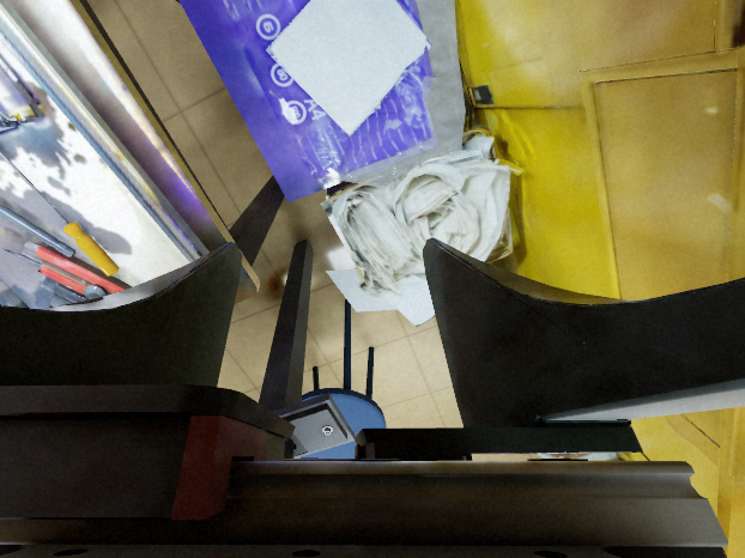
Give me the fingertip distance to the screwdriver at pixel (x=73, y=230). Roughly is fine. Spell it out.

Eleven inches.

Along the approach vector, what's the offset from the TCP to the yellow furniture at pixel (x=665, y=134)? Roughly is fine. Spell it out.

Seven inches.

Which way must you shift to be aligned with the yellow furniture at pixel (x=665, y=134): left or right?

Right.

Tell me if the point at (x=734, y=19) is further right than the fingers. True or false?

True.

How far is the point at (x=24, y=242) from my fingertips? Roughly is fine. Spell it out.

Thirteen inches.

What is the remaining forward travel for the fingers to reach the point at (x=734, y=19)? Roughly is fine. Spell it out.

Seven inches.

